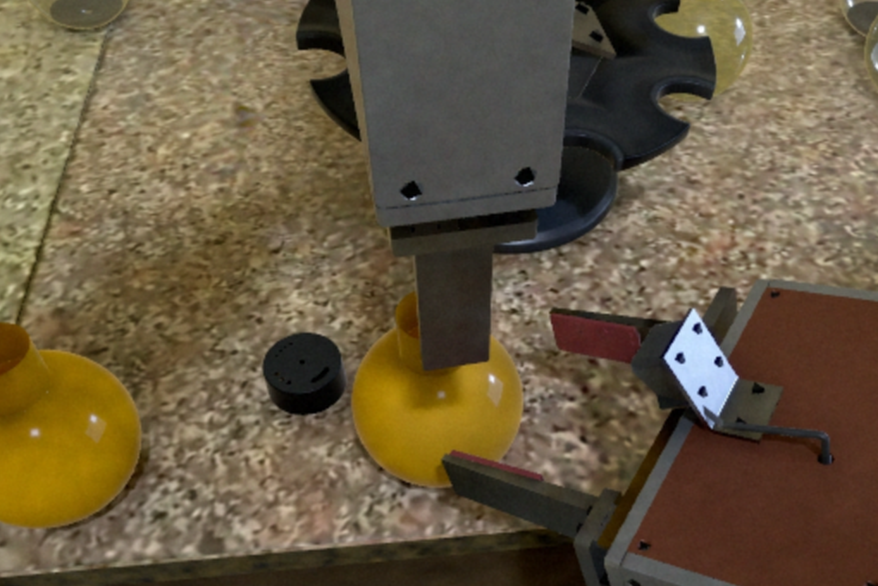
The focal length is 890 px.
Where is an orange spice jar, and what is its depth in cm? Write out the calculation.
Pixel: (71, 409)
Opposite edges: (45, 349), (45, 528)
Size in pixels = 528 - 349 = 179 px
Actual size: about 7.9 cm
Distance from the camera = focal length * actual size / size in pixels = 890 * 7.9 / 179 = 39.3 cm
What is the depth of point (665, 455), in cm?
31.5
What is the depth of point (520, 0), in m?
0.17
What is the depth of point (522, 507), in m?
0.35
